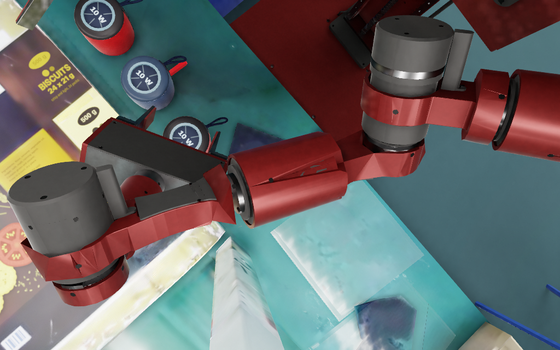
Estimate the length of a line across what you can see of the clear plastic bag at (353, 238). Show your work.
Physical span ≈ 20.8 cm
Opposite edges: (304, 277), (388, 212)
Apparent span = √((388 − 304)² + (277 − 212)²) = 106 px
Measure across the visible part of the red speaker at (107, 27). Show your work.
Physical span ≈ 9.0 cm
Opposite edges: (77, 27), (132, 27)
Apparent span = 132 − 77 = 55 px
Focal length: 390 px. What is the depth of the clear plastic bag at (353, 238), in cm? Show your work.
Distance from the camera = focal length × physical span ÷ apparent span = 390 × 20.8 ÷ 106 = 76.5 cm
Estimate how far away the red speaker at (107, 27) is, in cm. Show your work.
Distance from the camera = focal length × physical span ÷ apparent span = 390 × 9.0 ÷ 55 = 63.8 cm
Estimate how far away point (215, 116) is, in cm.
72.5
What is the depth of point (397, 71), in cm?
33.5
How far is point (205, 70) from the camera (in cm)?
72.4
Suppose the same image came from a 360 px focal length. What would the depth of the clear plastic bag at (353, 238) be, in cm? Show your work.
Distance from the camera = focal length × physical span ÷ apparent span = 360 × 20.8 ÷ 106 = 70.6 cm
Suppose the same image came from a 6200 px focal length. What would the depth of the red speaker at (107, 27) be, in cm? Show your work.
Distance from the camera = focal length × physical span ÷ apparent span = 6200 × 9.0 ÷ 55 = 1014.5 cm
